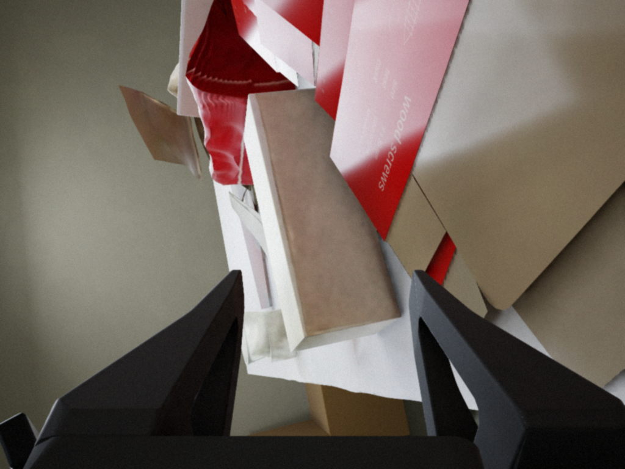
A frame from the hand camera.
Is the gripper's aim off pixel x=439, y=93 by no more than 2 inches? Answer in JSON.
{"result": false}
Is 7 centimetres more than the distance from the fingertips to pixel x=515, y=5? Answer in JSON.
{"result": false}
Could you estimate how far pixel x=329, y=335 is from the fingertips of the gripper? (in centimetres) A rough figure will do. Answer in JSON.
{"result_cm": 27}
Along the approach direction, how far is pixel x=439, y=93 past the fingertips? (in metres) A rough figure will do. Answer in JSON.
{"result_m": 0.14}
